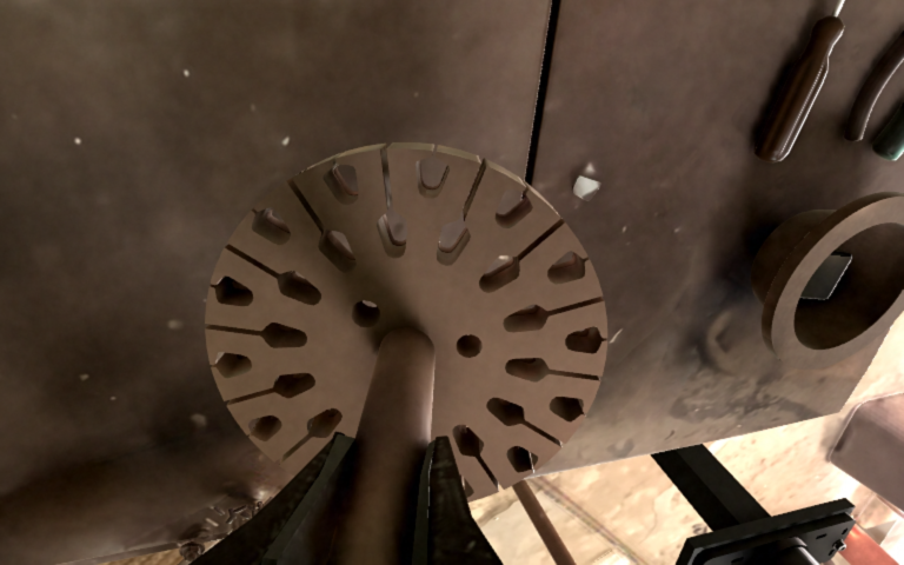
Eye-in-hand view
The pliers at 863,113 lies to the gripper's right.
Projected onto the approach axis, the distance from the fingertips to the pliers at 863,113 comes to 22.6 cm.
